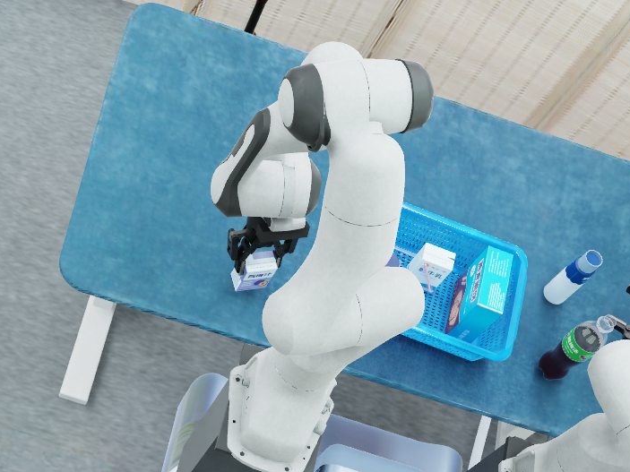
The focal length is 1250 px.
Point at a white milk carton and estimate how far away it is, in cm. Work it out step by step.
Location: (428, 261)
Opposite edges: (417, 253), (446, 277)
Size in the image = √((446 - 417)² + (277 - 253)²) = 38 px
Physical size ≈ 7.3 cm
Distance = focal length · physical size / size in the image = 1250 · 7.3 / 38 = 240.1 cm
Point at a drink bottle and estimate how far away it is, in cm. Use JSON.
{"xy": [572, 352], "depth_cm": 237.3}
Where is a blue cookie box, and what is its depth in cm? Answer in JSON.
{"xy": [490, 285], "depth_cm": 236.1}
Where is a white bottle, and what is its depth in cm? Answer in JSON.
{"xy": [588, 268], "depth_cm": 244.0}
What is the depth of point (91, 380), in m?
3.05
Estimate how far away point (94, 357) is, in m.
3.08
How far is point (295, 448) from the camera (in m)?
2.05
